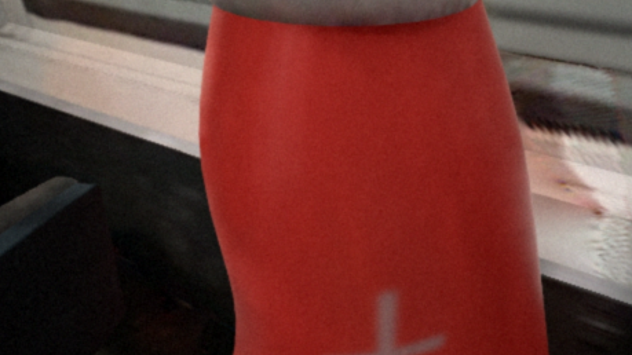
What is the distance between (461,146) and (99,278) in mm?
52

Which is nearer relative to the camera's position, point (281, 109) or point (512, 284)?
point (281, 109)

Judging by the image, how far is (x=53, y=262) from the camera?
0.066m

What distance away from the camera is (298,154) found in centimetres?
5.8

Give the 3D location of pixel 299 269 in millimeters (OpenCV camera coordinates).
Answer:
(-2, 11, 65)

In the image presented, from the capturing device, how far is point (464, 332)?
0.077 m

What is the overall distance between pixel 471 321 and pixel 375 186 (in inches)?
1.21

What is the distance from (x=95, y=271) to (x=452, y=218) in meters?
0.049

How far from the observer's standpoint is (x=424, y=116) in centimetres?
5.8

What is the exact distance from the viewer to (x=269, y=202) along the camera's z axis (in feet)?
0.201

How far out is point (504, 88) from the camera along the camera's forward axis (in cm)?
6.5

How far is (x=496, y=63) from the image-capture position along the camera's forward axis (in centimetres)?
6.3

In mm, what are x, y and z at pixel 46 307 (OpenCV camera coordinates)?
(-31, 15, 65)

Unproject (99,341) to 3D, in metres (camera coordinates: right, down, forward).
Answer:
(-0.030, 0.023, 0.077)

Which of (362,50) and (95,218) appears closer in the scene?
(362,50)

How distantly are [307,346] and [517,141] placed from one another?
40mm

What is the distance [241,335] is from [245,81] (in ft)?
0.141

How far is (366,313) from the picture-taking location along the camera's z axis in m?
0.069

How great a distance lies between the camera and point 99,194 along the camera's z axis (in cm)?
7.7
